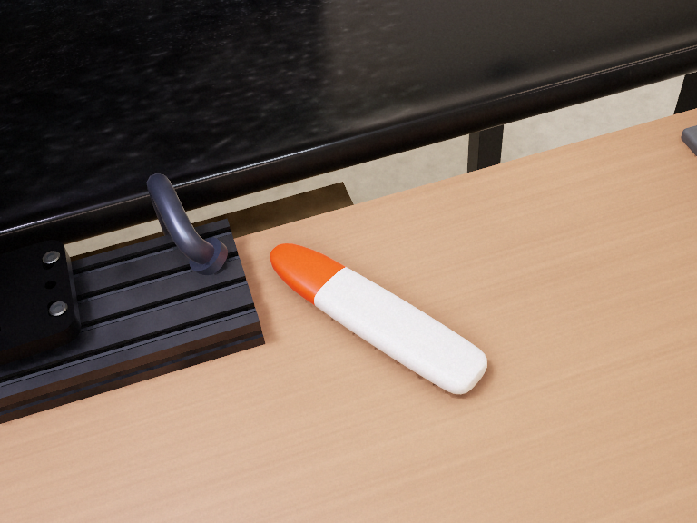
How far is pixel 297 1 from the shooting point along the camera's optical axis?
2.062 ft

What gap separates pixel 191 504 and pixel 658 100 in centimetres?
153.5

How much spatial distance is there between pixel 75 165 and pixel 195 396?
18.8 cm

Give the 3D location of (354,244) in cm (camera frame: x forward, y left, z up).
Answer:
(48.7, -0.4, 1.0)

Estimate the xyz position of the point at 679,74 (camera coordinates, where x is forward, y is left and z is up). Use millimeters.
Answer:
(568, -230, 130)

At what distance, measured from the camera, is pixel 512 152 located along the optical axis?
1603 millimetres

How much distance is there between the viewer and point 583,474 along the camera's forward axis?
1.254ft

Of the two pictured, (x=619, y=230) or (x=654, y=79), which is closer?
(x=619, y=230)

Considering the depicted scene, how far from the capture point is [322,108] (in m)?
0.542

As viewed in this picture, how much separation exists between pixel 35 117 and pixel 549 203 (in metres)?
0.346

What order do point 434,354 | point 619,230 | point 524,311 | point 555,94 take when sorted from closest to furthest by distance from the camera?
point 434,354 → point 524,311 → point 619,230 → point 555,94

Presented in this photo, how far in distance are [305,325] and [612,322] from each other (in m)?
0.165

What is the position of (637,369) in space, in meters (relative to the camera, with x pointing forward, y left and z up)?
(0.417, -0.147, -0.055)

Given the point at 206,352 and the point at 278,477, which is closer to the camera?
the point at 278,477

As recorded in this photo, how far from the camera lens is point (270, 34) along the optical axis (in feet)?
1.975

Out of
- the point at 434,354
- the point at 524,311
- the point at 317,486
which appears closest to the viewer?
the point at 317,486

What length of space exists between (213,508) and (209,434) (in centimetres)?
4.0

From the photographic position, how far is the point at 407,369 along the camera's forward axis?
0.427 m

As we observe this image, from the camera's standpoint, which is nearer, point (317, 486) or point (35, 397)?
point (317, 486)

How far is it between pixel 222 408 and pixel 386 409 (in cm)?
8.4

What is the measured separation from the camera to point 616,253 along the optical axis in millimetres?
468

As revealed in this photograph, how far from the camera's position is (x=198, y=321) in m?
0.437

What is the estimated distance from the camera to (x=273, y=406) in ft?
1.371
